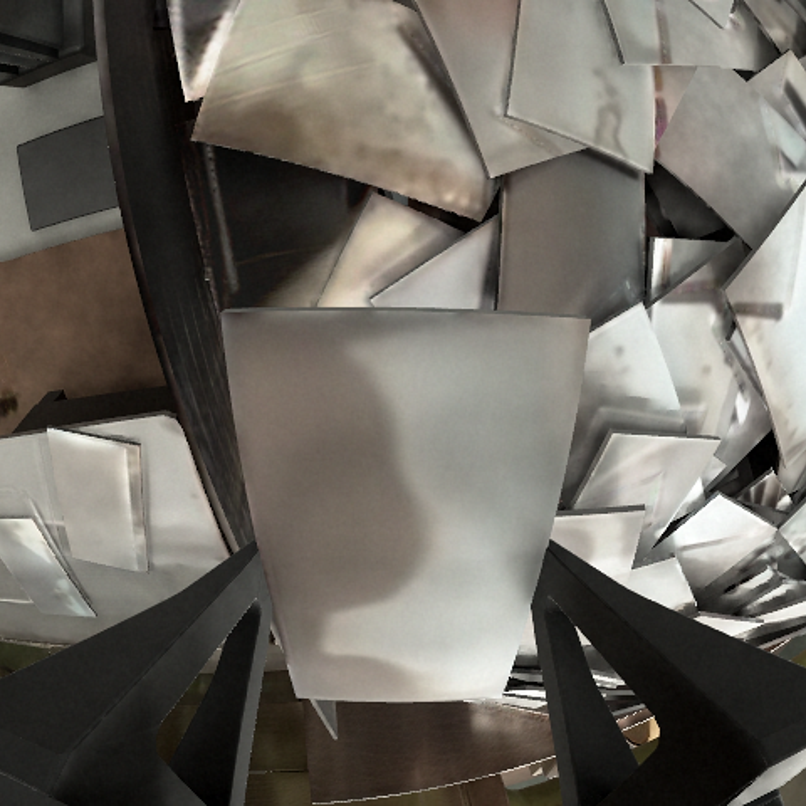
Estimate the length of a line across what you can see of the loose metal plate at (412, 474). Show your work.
True size: about 6.2 cm
Edges: (248, 504), (557, 504)
Apparent size = 557 - 248 = 309 px
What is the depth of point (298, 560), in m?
0.095
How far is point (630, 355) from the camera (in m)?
0.151
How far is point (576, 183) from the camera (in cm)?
13.7
